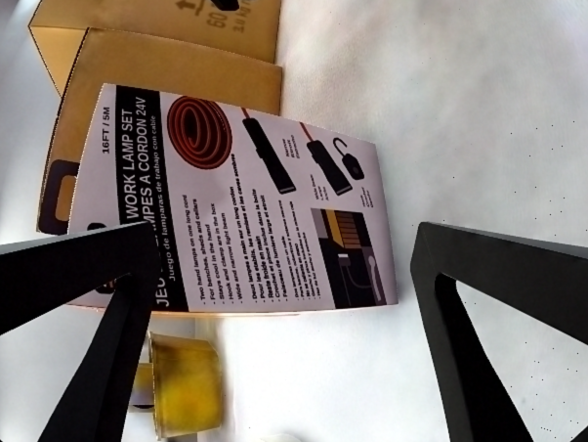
Camera-to-spot at (143,205) range? Measure in cm. Number only.

11.8

Camera-to-spot at (426,172) range? Measure in cm. Number only.

16.0

Camera-to-yellow container at (196,406) range? Measure in cm. Number only.

42.3

Camera-to-spot at (219,230) range? Measure in cm. Number only.

13.1

